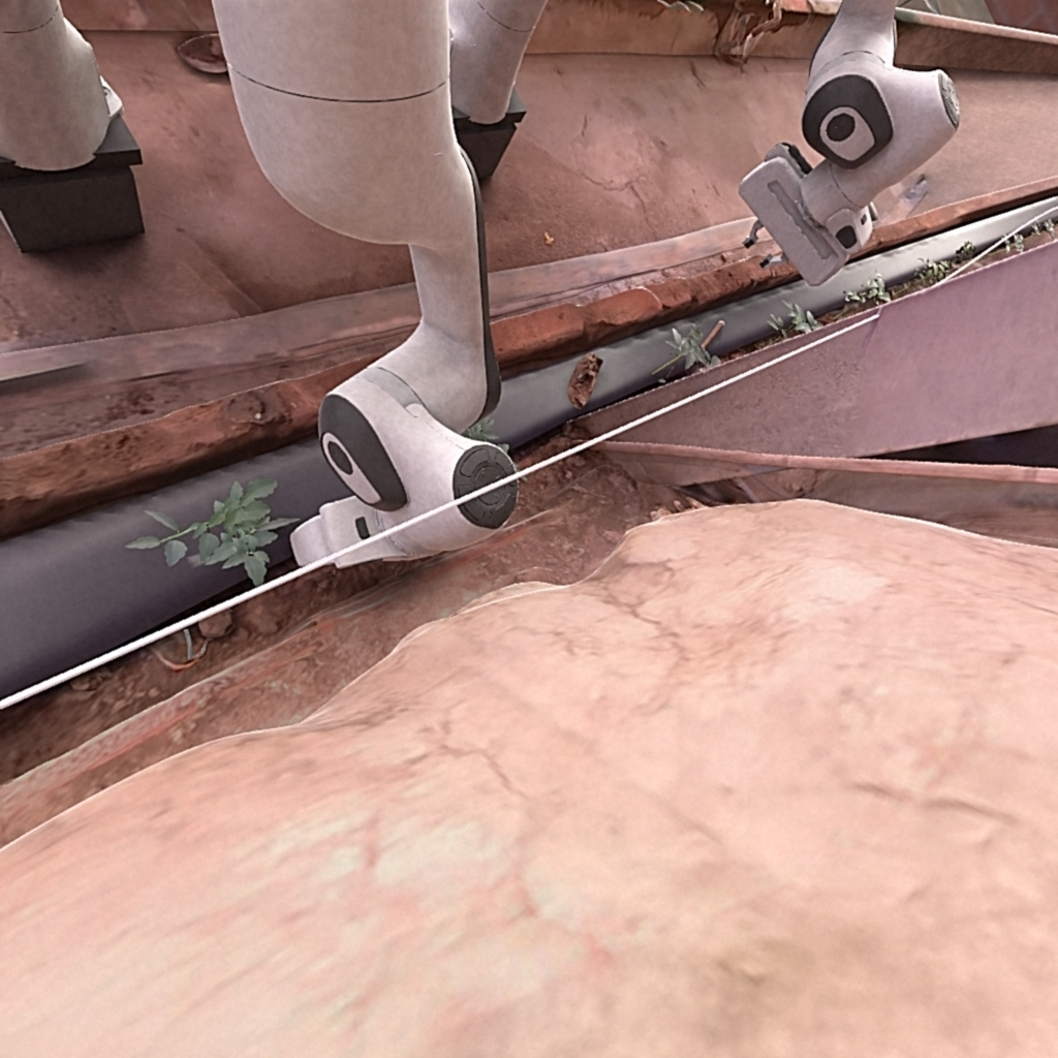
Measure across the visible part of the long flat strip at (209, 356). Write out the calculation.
Physical span ≈ 7.1 cm
Edges: (204, 324), (213, 375)
Apparent span = √((213 − 204)² + (375 − 324)²) = 52 px
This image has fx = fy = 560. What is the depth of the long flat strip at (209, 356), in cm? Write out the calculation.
Distance = focal length × physical span / apparent span = 560 × 7.1 / 52 = 76.5 cm
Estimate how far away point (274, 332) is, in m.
0.793
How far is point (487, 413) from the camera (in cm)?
54.7
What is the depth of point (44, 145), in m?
0.594
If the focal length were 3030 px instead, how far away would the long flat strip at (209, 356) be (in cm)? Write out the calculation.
Distance = focal length × physical span / apparent span = 3030 × 7.1 / 52 = 413.7 cm
